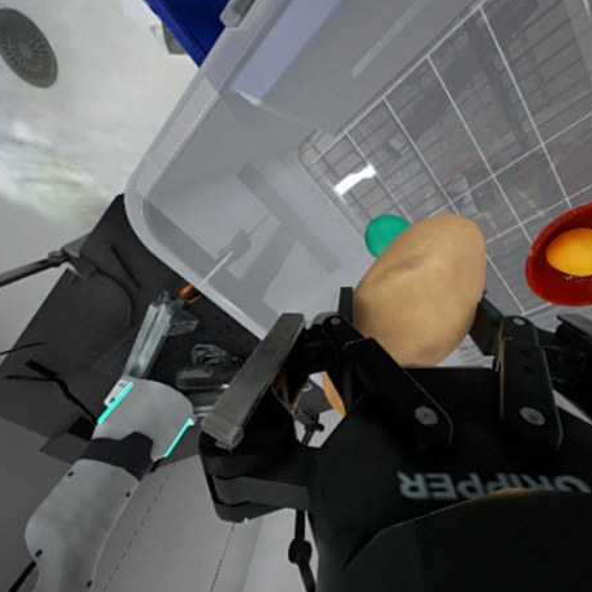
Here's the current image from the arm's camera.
Of the surface at (297,586) and the surface at (82,295), which sits deeper in the scene?
the surface at (297,586)

Is the surface at (116,138) farther from the camera than the surface at (524,539)?
yep

The surface at (300,419) — depth?
roughly 27.7 in

